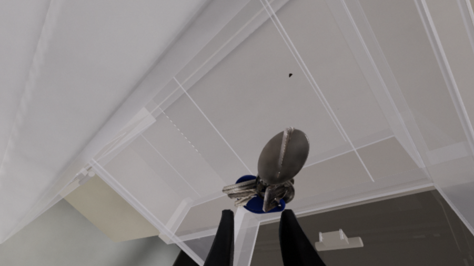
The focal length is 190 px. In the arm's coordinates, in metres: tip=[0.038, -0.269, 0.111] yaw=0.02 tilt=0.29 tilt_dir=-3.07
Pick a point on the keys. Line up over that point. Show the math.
Keys: at (275, 188)
Going straight down, the gripper lands at: (265, 186)
Offset right in the picture ≈ 0.007 m
Offset up in the picture ≈ 0.002 m
Picture right, in the arm's axes = (cos(yaw), sin(yaw)) = (cos(0.02), sin(0.02)) = (1.000, 0.020)
Picture up, in the arm's axes = (-sin(yaw), cos(yaw)) = (-0.020, 1.000)
Move = offset right × picture right + offset up × picture up = 0.007 × (1.000, 0.020) + 0.002 × (-0.020, 1.000) = (0.007, 0.002) m
Goal = tip + move = (0.038, -0.269) + (0.007, 0.002) = (0.045, -0.267) m
Distance to move = √(0.007² + 0.002²) = 0.007 m
Lined up before the move (within 0.02 m)? 0.007 < 0.02, so yes
